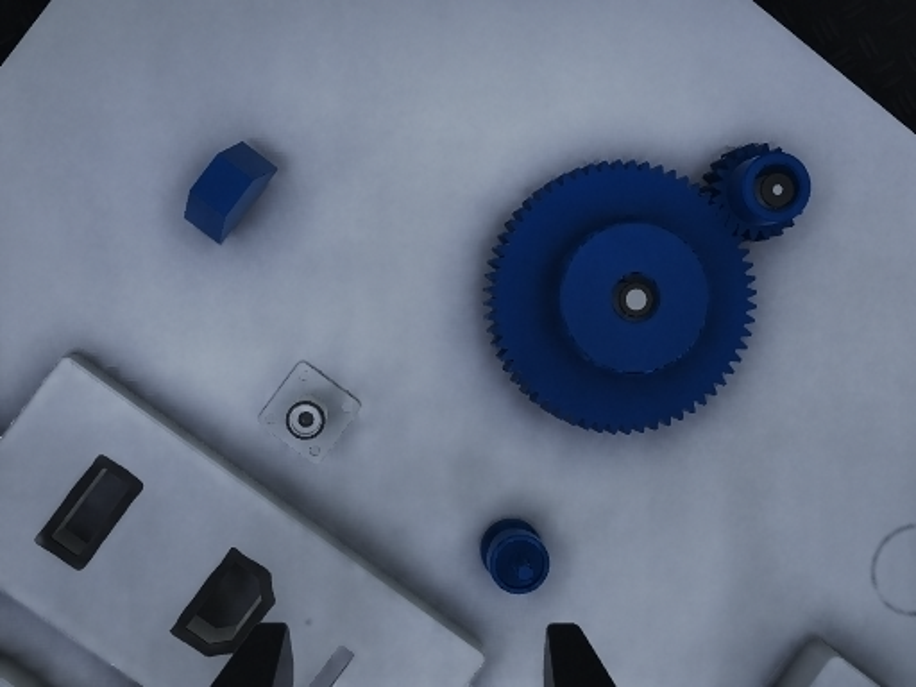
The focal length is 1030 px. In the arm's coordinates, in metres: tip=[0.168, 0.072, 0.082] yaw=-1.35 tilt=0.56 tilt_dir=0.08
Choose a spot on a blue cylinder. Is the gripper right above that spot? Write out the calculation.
Blue cylinder: at (512, 546)
Going straight down, the gripper lands at: (395, 496)
Error right in the picture ≈ 0.026 m
Error up in the picture ≈ -0.009 m
Picture right, in the arm's axes = (cos(yaw), sin(yaw)) = (cos(-1.35), sin(-1.35)) = (0.219, -0.976)
Picture up, in the arm's axes = (-sin(yaw), cos(yaw)) = (0.976, 0.219)
Move = error right · picture right + error up · picture up = 0.026 · (0.219, -0.976) + (-0.009) · (0.976, 0.219) = (-0.003, -0.027) m
Goal = tip + move = (0.168, 0.072) + (-0.003, -0.027) = (0.165, 0.045) m
Distance to move = √((-0.003)² + (-0.027)²) = 0.027 m
Lined up (within 0.02 m)? 0.027 ≥ 0.02, so no
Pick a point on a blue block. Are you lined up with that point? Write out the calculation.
Blue block: at (235, 167)
Going straight down, the gripper lands at: (395, 496)
Error right in the picture ≈ -0.034 m
Error up in the picture ≈ 0.073 m
Picture right, in the arm's axes = (cos(yaw), sin(yaw)) = (cos(-1.35), sin(-1.35)) = (0.219, -0.976)
Picture up, in the arm's axes = (-sin(yaw), cos(yaw)) = (0.976, 0.219)
Move = error right · picture right + error up · picture up = -0.034 · (0.219, -0.976) + 0.073 · (0.976, 0.219) = (0.064, 0.049) m
Goal = tip + move = (0.168, 0.072) + (0.064, 0.049) = (0.232, 0.121) m
Distance to move = √(0.064² + 0.049²) = 0.081 m
Lined up (within 0.02 m)? 0.081 ≥ 0.02, so no
